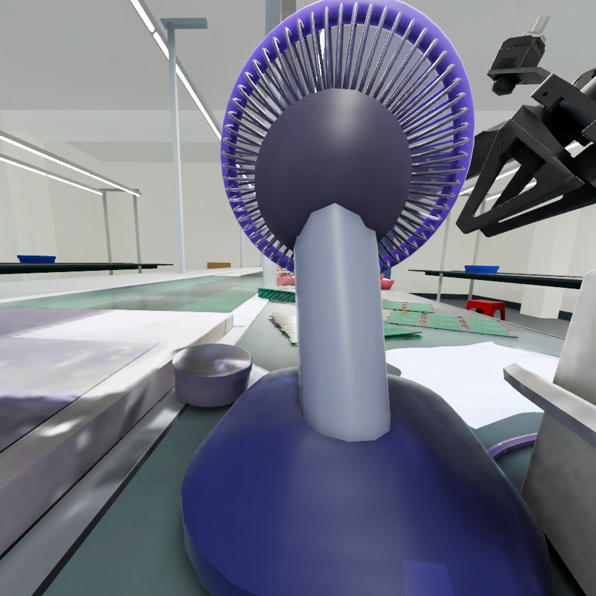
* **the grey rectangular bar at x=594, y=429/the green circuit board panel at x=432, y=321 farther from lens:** the green circuit board panel
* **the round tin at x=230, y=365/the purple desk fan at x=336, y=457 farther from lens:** the round tin
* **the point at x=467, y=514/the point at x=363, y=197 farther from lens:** the point at x=363, y=197
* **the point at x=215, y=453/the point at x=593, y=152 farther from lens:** the point at x=593, y=152
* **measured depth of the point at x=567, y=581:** 2.7in
